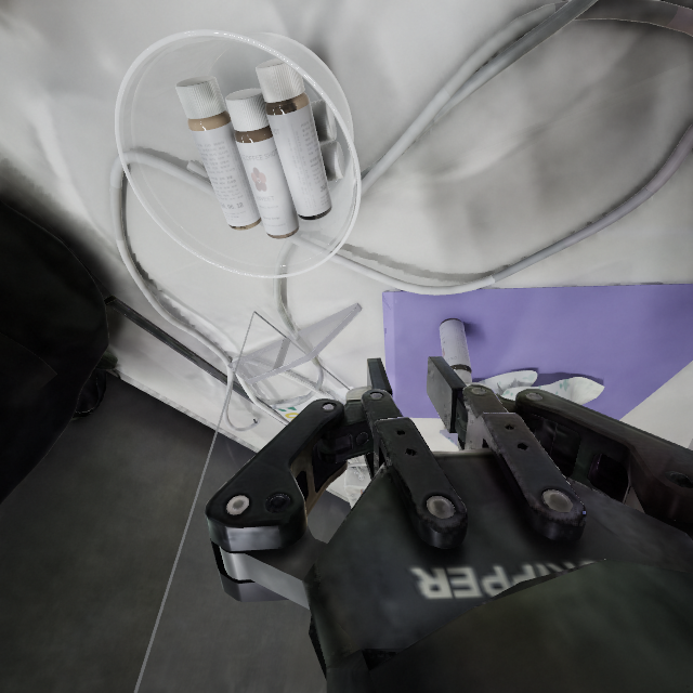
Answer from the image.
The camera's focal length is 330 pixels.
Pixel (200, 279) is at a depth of 323 mm.
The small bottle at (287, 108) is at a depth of 162 mm.
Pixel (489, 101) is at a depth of 191 mm.
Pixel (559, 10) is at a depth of 154 mm.
